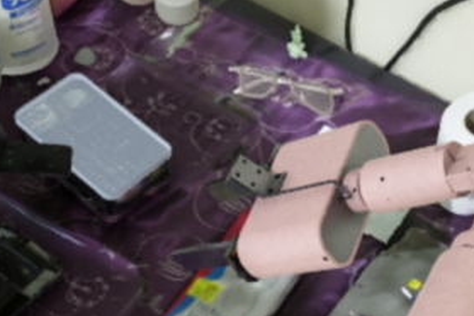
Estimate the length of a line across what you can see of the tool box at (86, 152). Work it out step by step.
Physical size ≈ 10.6 cm
Edge pixels: (61, 182), (126, 108)
Size in pixels = sqrt((126 - 61)^2 + (182 - 108)^2) = 98 px
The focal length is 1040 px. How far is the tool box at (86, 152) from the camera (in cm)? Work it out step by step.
Depth = focal length * physical size / size in pixels = 1040 * 10.6 / 98 = 112.5 cm
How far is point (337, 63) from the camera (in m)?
1.27
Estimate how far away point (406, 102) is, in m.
1.24
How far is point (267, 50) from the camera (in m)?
1.27
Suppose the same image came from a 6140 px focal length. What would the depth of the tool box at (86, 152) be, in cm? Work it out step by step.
Depth = focal length * physical size / size in pixels = 6140 * 10.6 / 98 = 664.1 cm
